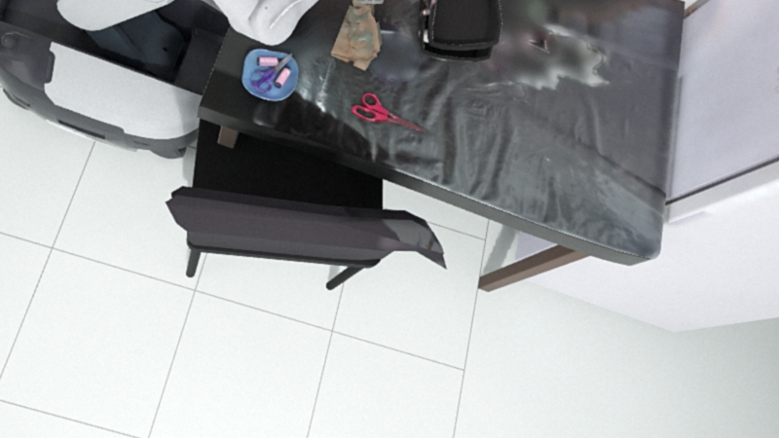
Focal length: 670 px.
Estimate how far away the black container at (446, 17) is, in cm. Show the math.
True size ≈ 19.2 cm
Edges: (419, 4), (499, 7)
Size in pixels = √((499 − 419)² + (7 − 4)²) = 80 px
Distance = focal length × true size ÷ size in pixels = 670 × 19.2 ÷ 80 = 160.8 cm
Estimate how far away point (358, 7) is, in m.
1.65
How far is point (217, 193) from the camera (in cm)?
128.9
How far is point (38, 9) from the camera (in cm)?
207.3
